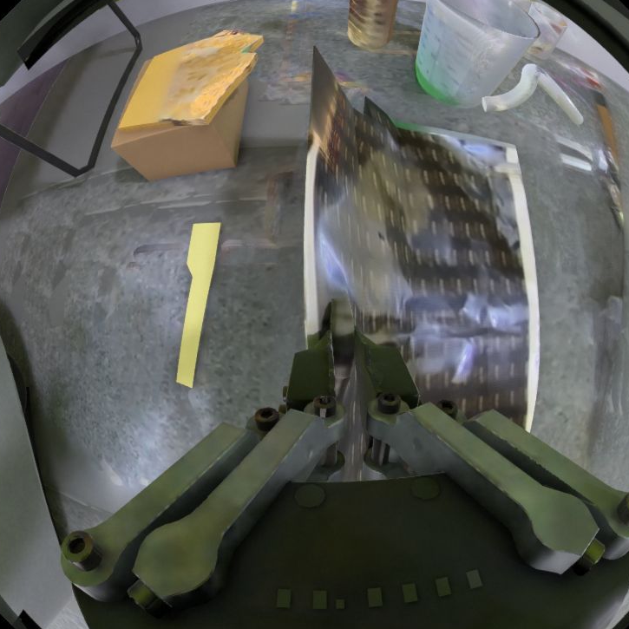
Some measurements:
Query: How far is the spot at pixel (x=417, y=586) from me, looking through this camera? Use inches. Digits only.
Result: 1.0
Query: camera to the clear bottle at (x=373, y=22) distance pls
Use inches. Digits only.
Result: 9.5
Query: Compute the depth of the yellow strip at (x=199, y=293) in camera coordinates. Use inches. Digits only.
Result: 11.0
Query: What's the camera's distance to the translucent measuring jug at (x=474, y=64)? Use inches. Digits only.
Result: 7.9
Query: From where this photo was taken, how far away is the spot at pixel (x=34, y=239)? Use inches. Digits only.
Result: 11.9
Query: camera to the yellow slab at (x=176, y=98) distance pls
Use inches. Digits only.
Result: 8.0
